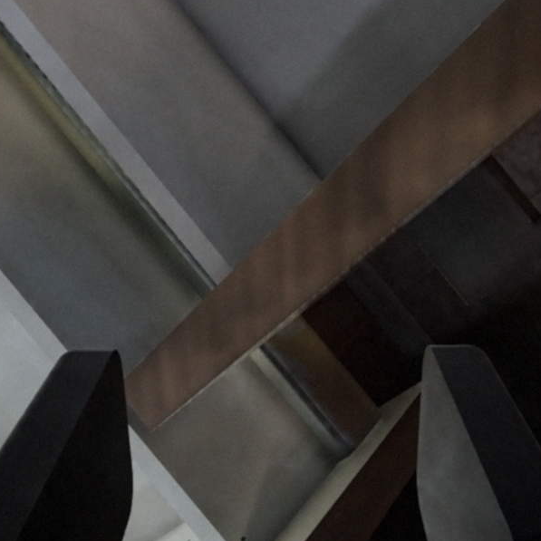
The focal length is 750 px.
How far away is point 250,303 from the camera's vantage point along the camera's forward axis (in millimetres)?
201

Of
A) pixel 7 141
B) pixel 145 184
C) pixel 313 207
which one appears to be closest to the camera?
pixel 313 207

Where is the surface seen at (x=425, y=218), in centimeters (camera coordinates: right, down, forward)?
(4.9, -1.6, 23.8)

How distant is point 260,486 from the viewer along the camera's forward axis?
302mm

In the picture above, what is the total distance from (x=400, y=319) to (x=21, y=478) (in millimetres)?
1097

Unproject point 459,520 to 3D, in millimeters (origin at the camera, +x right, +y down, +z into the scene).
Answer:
(17, 23, 66)

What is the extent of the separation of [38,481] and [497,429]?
3.9 centimetres

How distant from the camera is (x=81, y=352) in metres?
0.08

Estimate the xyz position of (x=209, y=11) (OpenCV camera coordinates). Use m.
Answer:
(-0.024, -0.103, 0.312)

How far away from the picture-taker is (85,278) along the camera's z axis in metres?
0.31

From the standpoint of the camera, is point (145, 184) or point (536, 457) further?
point (145, 184)

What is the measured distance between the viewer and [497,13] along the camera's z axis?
142mm

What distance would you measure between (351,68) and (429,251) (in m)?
0.09

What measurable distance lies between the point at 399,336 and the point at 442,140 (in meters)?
1.01

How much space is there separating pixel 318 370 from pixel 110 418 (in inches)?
10.35

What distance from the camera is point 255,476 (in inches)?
11.95

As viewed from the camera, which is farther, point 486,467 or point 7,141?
point 7,141

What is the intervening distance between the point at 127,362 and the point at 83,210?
0.07 m

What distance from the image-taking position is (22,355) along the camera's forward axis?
45.4 centimetres

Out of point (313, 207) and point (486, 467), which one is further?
point (313, 207)

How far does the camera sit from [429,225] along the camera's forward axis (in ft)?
0.78

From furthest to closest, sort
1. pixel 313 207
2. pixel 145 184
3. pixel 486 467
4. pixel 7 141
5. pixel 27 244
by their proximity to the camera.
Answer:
pixel 7 141 > pixel 27 244 > pixel 145 184 > pixel 313 207 > pixel 486 467

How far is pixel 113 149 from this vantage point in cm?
26.2
